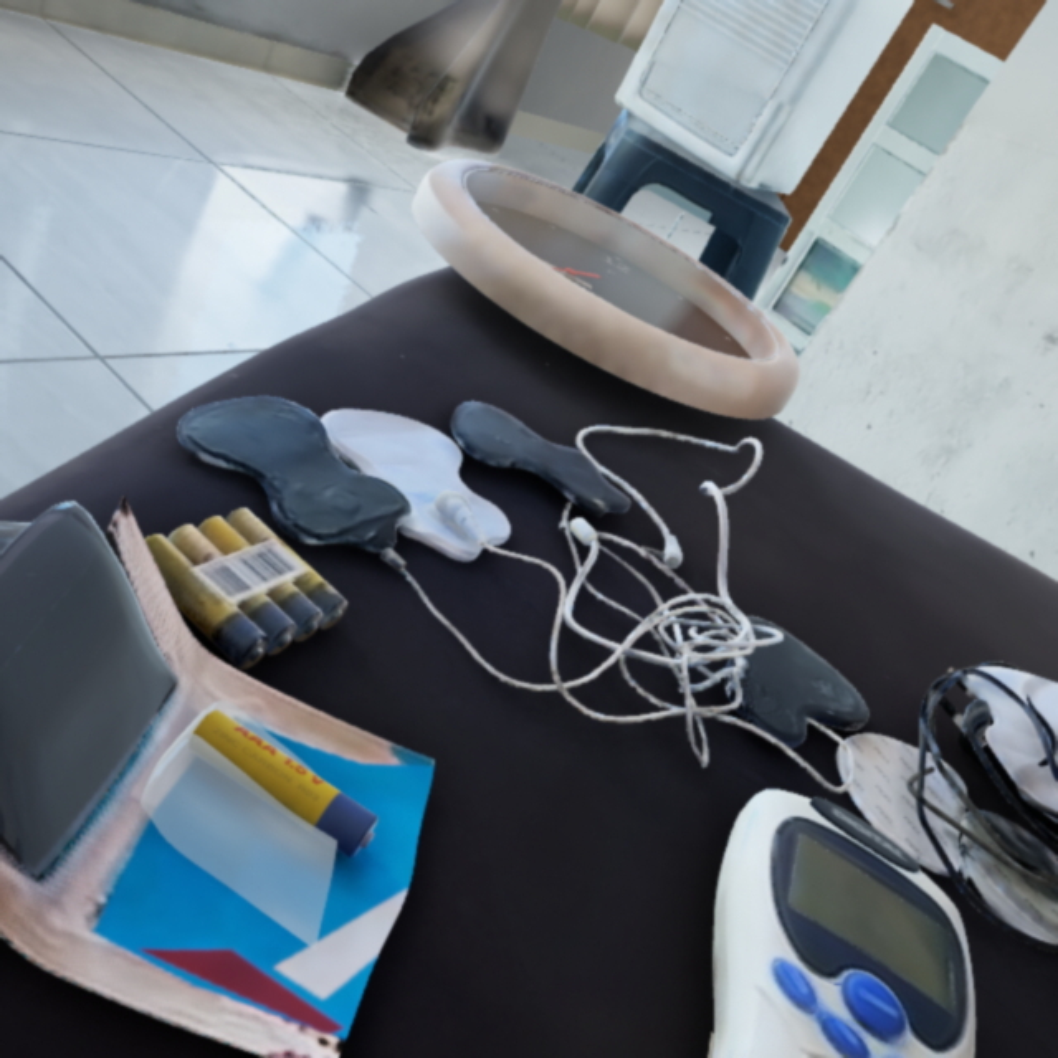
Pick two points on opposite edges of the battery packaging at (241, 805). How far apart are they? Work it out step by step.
Physical size ≈ 4.4 cm
Edge pixels: (168, 747), (331, 877)
Size in the image = √((331 − 168)² + (877 − 747)²) = 208 px
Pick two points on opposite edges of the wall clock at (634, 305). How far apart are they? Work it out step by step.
Physical size ≈ 22.8 cm
Edge pixels: (421, 183), (791, 395)
Size in the image = √((791 − 421)² + (395 − 183)²) = 426 px
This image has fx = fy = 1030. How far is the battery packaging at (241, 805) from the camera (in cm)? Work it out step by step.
Depth = focal length × physical size / size in the image = 1030 × 4.4 / 208 = 21.8 cm
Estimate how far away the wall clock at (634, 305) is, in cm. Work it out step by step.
Depth = focal length × physical size / size in the image = 1030 × 22.8 / 426 = 55.1 cm
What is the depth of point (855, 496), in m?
0.586
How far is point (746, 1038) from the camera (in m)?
0.205
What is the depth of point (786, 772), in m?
0.331
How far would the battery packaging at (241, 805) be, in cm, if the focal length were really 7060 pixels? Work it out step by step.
Depth = focal length × physical size / size in the image = 7060 × 4.4 / 208 = 149.3 cm
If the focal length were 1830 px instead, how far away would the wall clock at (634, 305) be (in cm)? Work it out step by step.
Depth = focal length × physical size / size in the image = 1830 × 22.8 / 426 = 97.9 cm
